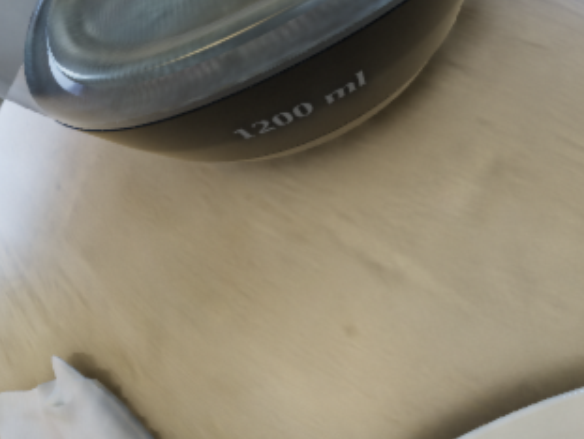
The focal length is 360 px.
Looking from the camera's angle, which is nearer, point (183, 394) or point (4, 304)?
point (183, 394)

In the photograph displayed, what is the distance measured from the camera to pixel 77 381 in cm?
11.7

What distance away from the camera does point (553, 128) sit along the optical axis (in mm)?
85

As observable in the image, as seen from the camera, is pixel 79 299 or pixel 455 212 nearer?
pixel 455 212

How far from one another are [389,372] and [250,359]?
43 mm

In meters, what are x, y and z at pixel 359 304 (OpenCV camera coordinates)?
(0.019, 0.024, 0.098)

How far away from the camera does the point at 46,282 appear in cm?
14.6

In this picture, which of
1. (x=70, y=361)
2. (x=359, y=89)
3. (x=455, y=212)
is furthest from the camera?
(x=70, y=361)

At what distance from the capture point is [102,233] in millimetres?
135

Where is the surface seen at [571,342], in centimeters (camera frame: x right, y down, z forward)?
(7.8, 3.8, 7.6)

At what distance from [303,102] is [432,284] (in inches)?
2.40

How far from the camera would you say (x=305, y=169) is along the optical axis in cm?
10.9

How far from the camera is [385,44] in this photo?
0.058 meters

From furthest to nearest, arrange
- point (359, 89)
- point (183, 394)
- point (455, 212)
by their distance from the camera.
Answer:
1. point (183, 394)
2. point (455, 212)
3. point (359, 89)

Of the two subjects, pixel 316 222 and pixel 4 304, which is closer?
pixel 316 222

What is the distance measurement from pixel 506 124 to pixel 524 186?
0.020 m

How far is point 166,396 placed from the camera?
115 mm

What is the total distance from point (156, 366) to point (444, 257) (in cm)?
10.5

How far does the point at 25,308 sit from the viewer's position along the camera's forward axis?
151 mm

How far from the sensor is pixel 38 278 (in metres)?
0.148

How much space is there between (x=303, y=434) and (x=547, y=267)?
0.291 feet

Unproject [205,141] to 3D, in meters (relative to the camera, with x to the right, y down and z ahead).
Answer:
(-0.019, -0.016, 0.074)

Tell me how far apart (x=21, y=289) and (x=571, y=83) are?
26.1 centimetres
